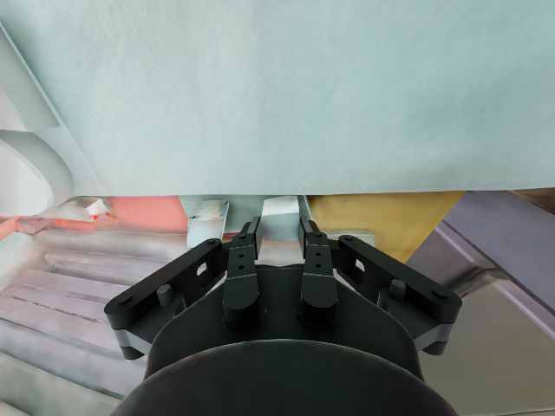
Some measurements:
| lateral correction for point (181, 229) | Left |
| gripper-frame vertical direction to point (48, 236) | Down |
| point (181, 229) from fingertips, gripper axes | Left by 10.6 cm, down by 1.5 cm, forward by 3.0 cm |
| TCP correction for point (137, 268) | Left by 14.9 cm, down by 5.2 cm |
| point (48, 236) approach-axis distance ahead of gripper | 1.7 cm |
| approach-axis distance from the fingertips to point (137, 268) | 1.2 cm |
